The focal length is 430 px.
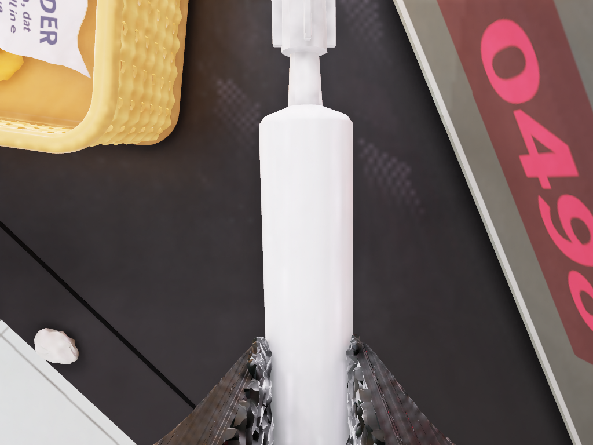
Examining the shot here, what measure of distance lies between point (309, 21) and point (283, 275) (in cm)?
4.6

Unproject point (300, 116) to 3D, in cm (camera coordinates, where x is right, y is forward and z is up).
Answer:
(0.1, 7.6, 1.9)

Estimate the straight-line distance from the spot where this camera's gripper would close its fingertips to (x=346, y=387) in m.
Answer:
0.012

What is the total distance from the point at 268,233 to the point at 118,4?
0.176 feet

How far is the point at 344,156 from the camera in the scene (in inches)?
3.13

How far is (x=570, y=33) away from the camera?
6.9cm

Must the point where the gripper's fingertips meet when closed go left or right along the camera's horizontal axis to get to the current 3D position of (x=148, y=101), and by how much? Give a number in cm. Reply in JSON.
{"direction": "left", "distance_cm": 4.1}

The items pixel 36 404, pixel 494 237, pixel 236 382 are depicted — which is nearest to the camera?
pixel 236 382

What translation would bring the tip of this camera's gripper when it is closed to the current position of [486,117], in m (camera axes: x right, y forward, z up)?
(0.041, 0.004, 0.055)

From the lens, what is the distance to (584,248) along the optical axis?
8.8cm

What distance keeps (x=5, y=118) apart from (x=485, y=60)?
0.443 feet

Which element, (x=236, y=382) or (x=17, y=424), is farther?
(x=17, y=424)

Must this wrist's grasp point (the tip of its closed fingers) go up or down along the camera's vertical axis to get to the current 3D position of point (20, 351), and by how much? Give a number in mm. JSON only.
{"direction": "down", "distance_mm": 269}

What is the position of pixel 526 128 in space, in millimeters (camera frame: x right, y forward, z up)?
(47, 88, 19)

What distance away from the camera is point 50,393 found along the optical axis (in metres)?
1.023

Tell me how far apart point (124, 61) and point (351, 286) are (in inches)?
2.69

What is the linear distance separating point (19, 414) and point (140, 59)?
123.2 centimetres

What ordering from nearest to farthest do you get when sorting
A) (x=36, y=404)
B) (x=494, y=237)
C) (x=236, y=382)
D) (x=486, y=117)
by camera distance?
1. (x=236, y=382)
2. (x=486, y=117)
3. (x=494, y=237)
4. (x=36, y=404)

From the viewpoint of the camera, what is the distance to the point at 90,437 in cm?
103.7

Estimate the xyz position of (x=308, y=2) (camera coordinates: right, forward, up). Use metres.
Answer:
(0.002, 0.076, 0.038)

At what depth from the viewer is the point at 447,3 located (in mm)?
94

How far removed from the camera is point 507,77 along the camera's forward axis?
87mm

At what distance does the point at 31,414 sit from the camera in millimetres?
1036

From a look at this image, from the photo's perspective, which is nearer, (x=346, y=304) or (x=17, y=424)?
(x=346, y=304)

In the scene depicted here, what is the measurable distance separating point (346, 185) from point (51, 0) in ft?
0.285

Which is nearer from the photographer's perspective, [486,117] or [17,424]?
[486,117]

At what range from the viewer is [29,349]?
3.300 ft
